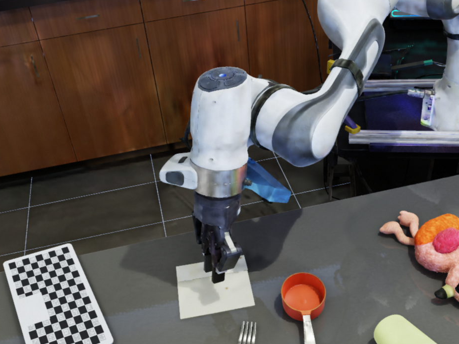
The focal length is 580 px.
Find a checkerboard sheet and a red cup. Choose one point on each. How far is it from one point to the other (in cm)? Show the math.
Checkerboard sheet: pixel (52, 276), depth ≈ 105.9 cm
Red cup: pixel (295, 300), depth ≈ 97.3 cm
Gap in the image plane ≈ 43.7 cm
Depth gap = 105.9 − 97.3 = 8.6 cm
Distance = √(gap in the image plane² + depth gap²) = √(43.7² + 8.6²) = 44.5 cm
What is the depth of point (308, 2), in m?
2.60
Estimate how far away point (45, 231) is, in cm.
259.0
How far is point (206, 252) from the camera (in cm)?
97.8
